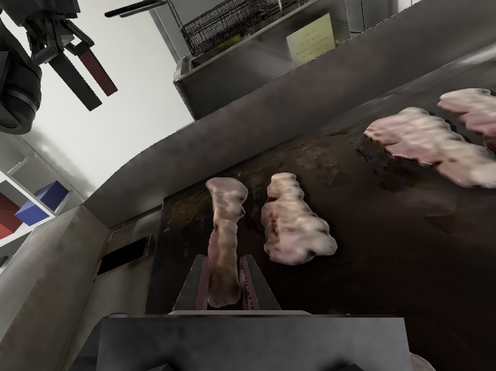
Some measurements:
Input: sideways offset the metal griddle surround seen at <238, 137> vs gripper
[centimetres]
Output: 2.0 centimetres right
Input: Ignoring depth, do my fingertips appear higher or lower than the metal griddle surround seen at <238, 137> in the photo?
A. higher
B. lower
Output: B
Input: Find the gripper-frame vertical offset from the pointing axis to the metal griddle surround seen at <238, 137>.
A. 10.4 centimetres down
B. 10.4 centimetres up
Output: B
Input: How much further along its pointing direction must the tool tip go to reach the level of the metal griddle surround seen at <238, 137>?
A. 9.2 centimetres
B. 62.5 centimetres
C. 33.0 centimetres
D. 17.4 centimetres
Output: D
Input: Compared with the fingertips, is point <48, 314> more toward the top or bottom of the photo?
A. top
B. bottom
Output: B
